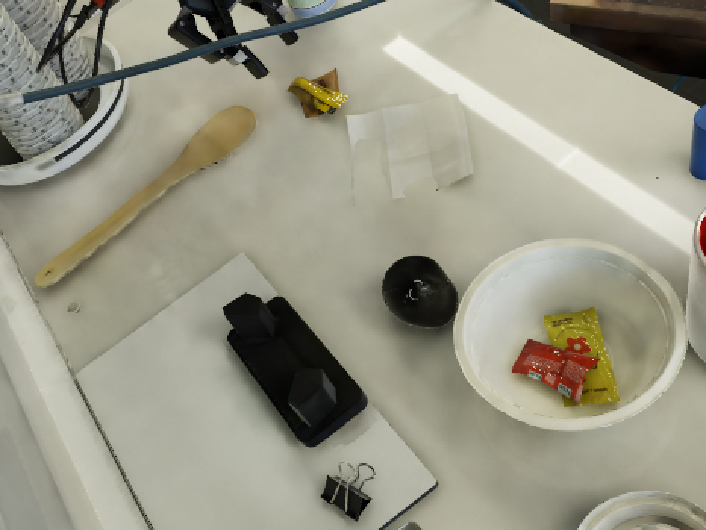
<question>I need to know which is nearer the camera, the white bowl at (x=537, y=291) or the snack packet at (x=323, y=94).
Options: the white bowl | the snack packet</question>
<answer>the white bowl</answer>
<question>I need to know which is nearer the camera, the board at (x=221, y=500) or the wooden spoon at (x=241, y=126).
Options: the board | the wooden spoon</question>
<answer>the board</answer>
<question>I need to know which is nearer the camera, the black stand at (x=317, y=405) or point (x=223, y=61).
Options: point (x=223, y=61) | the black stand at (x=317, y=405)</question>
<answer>the black stand at (x=317, y=405)</answer>
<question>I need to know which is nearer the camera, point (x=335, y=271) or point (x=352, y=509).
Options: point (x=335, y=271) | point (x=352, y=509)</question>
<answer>point (x=352, y=509)</answer>
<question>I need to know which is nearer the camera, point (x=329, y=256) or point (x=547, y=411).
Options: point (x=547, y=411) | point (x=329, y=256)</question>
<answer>point (x=547, y=411)</answer>
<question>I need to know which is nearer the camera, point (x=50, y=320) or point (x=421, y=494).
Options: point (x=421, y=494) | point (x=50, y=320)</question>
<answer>point (x=421, y=494)</answer>
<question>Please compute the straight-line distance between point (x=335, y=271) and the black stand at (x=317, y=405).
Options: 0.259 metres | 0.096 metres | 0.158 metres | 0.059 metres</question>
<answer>0.158 metres</answer>
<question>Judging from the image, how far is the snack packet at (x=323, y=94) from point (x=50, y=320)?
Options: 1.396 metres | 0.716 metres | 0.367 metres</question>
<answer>0.367 metres</answer>
